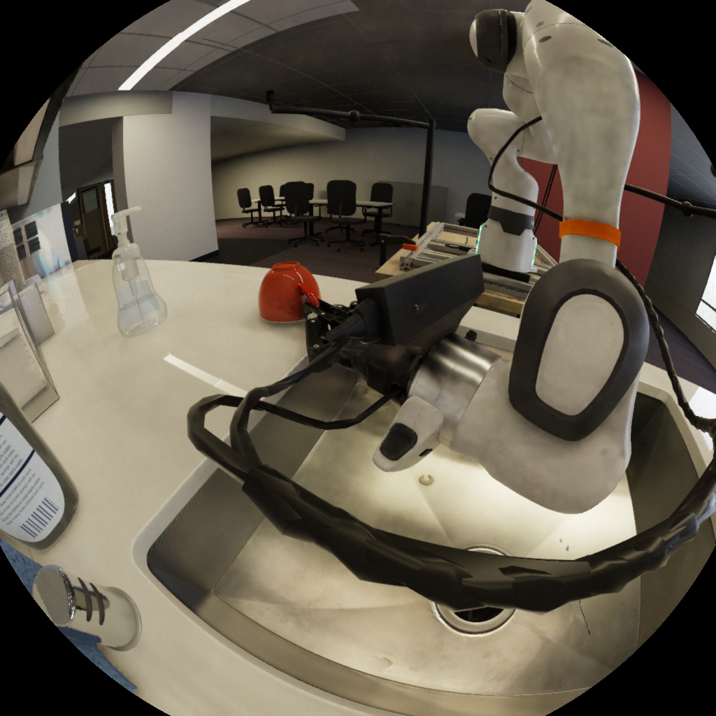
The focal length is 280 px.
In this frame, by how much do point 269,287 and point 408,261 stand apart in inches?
16.38

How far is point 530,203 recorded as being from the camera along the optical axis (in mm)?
235

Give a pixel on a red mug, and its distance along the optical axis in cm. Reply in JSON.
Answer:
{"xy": [291, 282], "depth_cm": 33.3}

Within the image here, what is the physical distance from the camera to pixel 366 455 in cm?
39.0

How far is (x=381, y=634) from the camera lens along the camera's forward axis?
0.188 m

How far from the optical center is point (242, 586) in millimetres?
218

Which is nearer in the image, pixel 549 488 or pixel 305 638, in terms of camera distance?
pixel 549 488

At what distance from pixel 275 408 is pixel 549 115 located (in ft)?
1.012

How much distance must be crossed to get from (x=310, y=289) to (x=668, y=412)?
0.597m

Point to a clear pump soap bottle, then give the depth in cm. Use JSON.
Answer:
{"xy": [133, 320], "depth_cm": 31.1}

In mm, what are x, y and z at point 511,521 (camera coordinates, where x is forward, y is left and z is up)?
(295, -210, -225)

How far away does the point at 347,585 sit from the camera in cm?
23.8

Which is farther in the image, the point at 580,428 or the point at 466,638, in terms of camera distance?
the point at 466,638

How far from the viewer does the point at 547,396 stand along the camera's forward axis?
132mm

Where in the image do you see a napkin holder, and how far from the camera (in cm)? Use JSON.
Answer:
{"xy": [44, 328], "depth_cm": 30.5}

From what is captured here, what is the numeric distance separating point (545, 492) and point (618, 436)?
2.44 inches

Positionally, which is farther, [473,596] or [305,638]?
[305,638]

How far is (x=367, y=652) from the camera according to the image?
16.9 cm

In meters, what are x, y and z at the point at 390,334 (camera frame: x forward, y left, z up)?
(0.151, -0.018, 0.013)

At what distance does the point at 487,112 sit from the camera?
39.0cm
